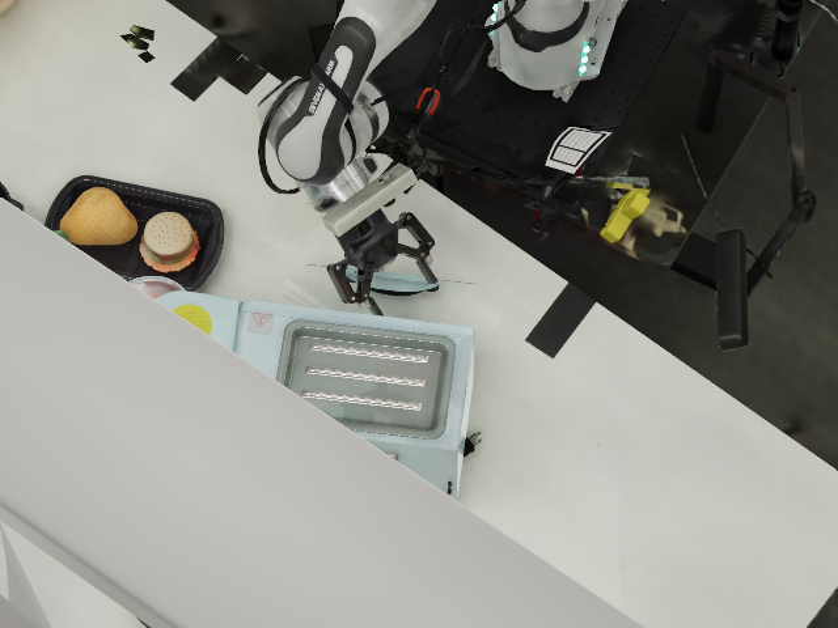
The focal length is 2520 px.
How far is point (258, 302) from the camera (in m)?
3.384
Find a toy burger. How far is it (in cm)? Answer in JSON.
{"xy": [172, 254], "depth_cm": 358.5}
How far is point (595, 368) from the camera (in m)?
3.564
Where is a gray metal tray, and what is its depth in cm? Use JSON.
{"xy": [415, 376], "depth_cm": 334.6}
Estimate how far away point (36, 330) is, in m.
1.683
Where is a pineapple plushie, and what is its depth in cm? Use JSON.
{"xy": [96, 206], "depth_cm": 357.1}
